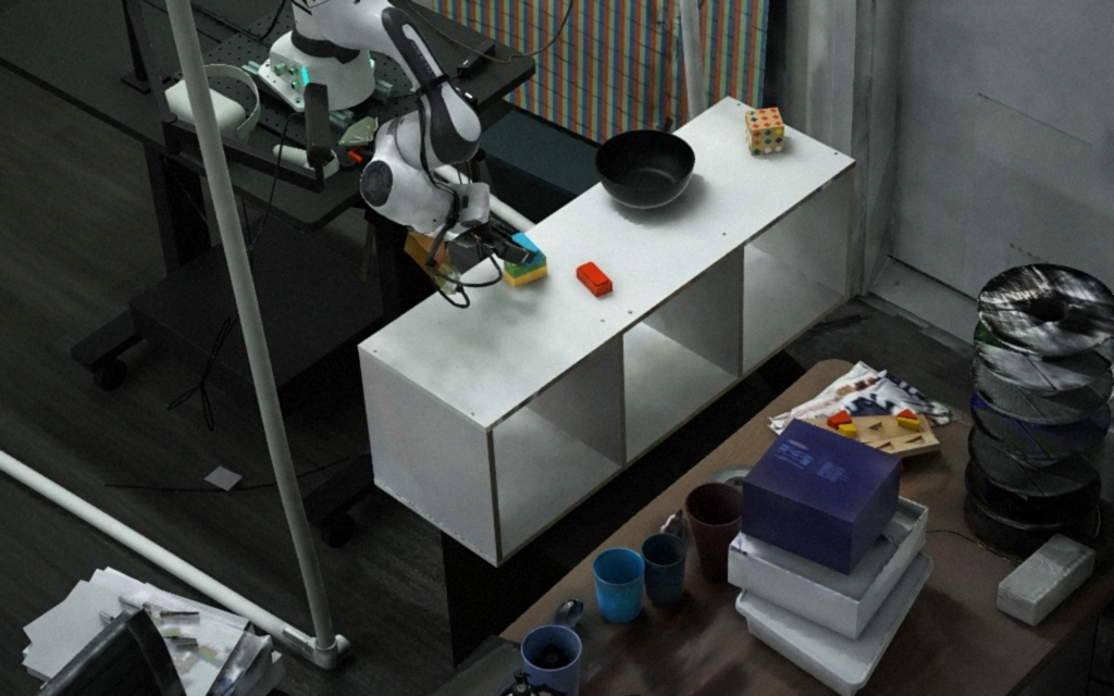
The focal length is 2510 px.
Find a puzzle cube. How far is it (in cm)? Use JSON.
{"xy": [756, 134], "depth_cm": 437.0}
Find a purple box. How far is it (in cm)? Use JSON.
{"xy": [846, 482], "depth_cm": 353.8}
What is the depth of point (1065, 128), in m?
4.848
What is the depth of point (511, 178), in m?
5.534
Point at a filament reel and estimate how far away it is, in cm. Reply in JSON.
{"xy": [1034, 437], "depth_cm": 365.4}
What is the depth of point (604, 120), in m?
5.435
